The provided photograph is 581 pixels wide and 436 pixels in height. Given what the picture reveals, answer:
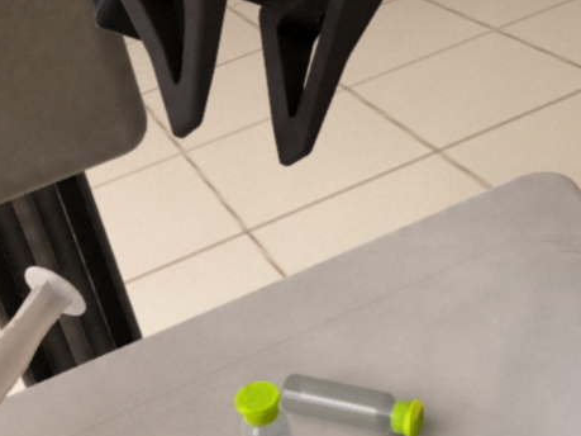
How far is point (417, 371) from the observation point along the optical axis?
0.46 m

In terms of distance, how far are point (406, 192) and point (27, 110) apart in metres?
1.46

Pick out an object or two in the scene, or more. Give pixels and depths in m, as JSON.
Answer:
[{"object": "translucent vial", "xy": [346, 411], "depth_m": 0.422}, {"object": "syringe", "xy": [6, 364], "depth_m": 0.267}]

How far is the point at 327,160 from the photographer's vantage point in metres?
2.12

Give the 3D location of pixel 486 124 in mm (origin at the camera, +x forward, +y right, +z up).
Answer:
(2118, 426, 202)

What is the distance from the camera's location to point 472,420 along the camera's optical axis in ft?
1.39

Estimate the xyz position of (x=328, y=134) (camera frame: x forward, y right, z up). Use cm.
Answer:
(223.0, 8.7, 19.2)

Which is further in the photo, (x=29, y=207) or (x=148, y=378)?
(x=29, y=207)

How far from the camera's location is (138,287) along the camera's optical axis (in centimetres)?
183.6

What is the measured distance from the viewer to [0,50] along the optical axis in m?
0.51

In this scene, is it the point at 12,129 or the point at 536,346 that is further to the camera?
the point at 12,129

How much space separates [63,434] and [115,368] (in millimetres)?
50

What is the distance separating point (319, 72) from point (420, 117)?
194.2 centimetres

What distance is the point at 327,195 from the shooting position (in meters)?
1.99

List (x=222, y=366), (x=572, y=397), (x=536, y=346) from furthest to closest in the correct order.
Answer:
1. (x=222, y=366)
2. (x=536, y=346)
3. (x=572, y=397)

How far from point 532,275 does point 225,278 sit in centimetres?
132.6

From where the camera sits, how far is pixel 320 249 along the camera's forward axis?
1.82 m

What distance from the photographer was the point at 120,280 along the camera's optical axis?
753mm
